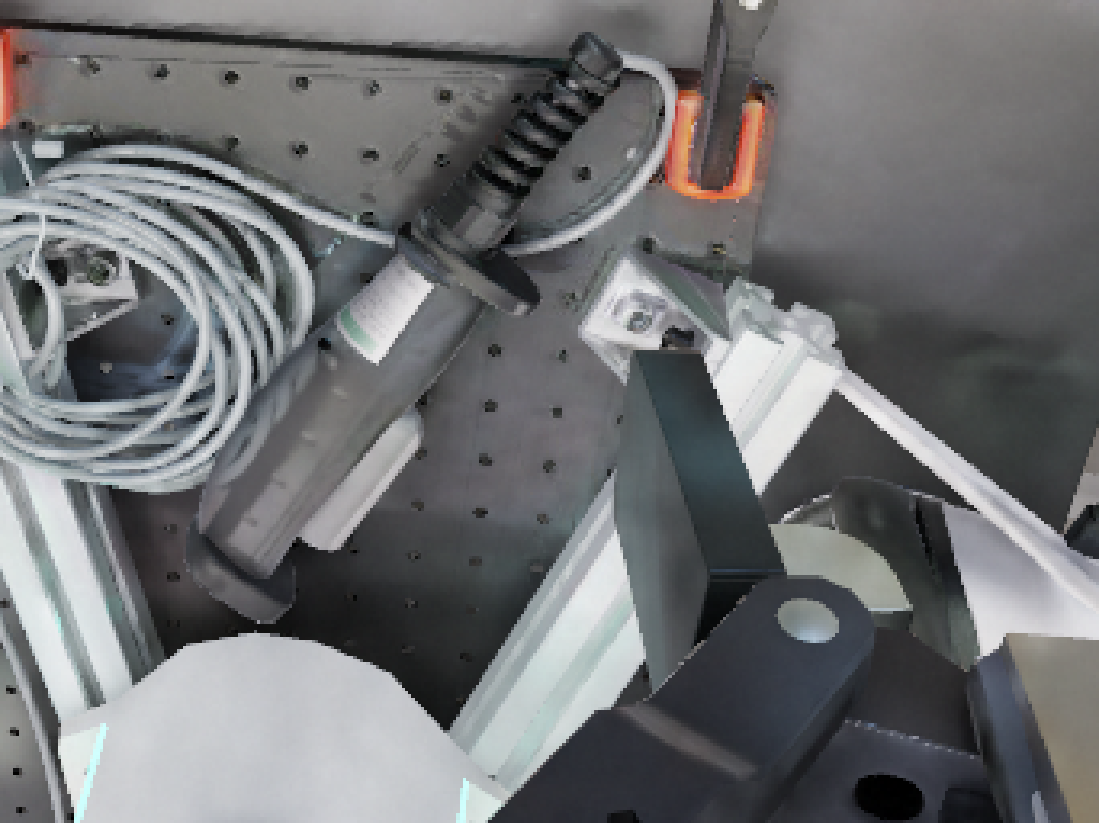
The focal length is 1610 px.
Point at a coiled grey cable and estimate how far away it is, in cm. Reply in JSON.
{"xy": [72, 448], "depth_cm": 59.9}
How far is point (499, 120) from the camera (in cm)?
56.3
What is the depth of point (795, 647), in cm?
12.8
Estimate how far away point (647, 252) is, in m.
0.579
